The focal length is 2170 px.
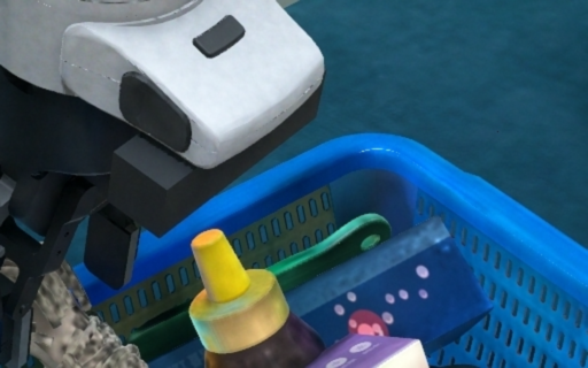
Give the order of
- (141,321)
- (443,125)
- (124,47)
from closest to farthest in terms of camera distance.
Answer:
(124,47), (141,321), (443,125)

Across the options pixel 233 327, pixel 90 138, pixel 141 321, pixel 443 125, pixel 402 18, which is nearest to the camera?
pixel 90 138

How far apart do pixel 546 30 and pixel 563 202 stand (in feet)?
0.540

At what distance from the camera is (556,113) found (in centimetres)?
123.1

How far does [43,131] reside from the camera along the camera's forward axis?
794 mm

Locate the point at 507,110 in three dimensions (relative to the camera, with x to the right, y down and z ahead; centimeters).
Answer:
(12.1, -4.1, 123.3)

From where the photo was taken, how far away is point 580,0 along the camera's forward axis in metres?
1.321

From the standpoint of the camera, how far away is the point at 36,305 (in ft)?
3.006

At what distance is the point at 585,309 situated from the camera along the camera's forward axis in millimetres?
959

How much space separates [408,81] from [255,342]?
39.2cm

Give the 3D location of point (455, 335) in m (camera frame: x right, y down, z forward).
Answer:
(0.075, 0.070, 1.011)

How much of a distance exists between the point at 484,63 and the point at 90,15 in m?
0.558

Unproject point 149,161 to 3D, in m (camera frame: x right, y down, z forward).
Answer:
(-0.050, -0.008, 0.755)

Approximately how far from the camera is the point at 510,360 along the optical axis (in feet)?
3.309

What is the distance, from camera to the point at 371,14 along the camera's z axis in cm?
131.3

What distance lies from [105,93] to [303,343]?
0.191m

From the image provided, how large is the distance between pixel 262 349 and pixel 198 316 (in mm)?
30

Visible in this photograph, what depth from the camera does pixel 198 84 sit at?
0.745 m

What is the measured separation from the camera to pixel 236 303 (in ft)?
2.941

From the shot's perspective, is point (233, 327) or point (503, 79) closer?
point (233, 327)

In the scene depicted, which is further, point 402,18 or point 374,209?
point 402,18

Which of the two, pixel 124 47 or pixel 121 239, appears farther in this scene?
pixel 121 239

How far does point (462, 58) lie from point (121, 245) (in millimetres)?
410
